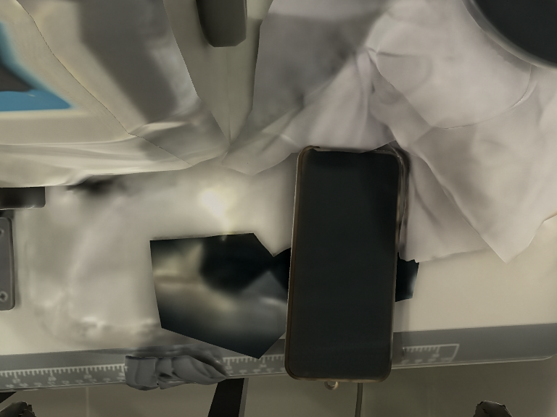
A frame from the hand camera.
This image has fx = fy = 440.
Point (240, 316) sits 30.6 cm from the camera.
Of point (326, 314) and point (93, 43), the lower depth value goes to point (93, 43).
Along the camera's viewing axis, the black cloth scrap near (239, 269) is 30.7 cm out.
